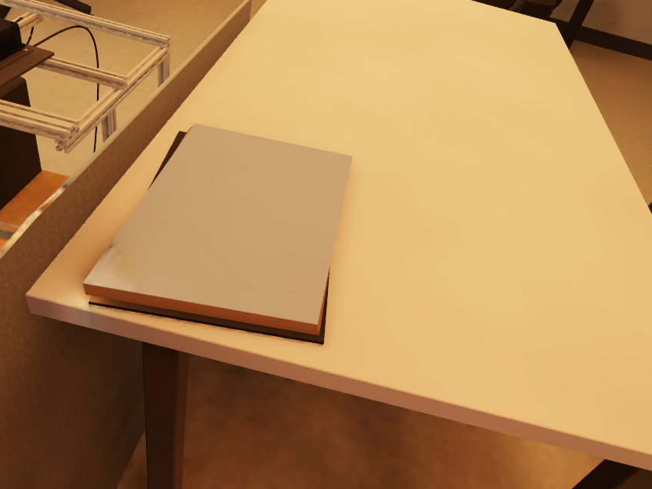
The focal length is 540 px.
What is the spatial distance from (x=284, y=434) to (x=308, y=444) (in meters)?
0.056

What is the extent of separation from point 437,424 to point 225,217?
915 mm

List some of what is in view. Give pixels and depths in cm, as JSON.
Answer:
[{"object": "grey slab", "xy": [244, 266], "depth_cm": 53.3}]

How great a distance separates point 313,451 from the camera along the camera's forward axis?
1.170 meters

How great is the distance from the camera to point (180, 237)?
545 mm

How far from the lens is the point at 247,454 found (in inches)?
44.75

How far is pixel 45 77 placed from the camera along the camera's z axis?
2069mm

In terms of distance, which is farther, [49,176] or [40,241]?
[49,176]

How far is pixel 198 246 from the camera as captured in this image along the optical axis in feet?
1.772

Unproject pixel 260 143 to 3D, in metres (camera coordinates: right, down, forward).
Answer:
(-0.085, -0.131, 0.701)

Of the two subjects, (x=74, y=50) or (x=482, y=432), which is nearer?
(x=482, y=432)

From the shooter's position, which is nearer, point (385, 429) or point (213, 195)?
point (213, 195)

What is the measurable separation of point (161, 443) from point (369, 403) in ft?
2.198

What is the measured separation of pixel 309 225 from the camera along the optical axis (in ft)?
1.963

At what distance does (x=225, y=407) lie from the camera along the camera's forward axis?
1.207 metres

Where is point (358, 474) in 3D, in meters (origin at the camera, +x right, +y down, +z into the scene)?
(0.068, 0.488, 1.153)

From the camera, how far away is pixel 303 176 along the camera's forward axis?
2.182ft

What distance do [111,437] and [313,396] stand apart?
0.486 meters
